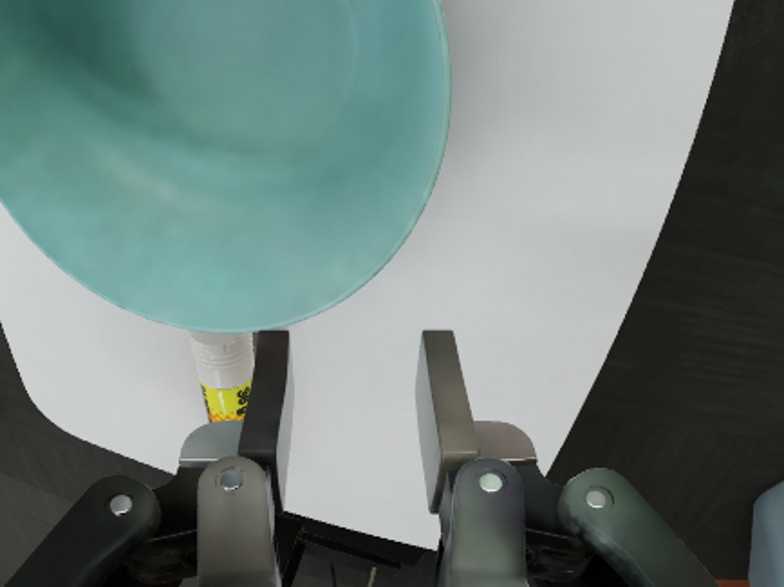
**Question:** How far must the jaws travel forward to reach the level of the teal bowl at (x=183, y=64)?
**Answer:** approximately 12.4 cm

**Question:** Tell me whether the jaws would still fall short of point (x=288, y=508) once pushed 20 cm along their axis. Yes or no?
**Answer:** no

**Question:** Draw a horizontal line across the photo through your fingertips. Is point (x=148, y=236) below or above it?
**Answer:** above

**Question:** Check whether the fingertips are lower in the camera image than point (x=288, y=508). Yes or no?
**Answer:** no

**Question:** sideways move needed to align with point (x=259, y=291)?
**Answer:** 3.3 cm left

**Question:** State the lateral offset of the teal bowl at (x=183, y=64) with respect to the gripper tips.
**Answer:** 6.6 cm left

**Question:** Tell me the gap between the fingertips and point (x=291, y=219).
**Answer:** approximately 9.9 cm

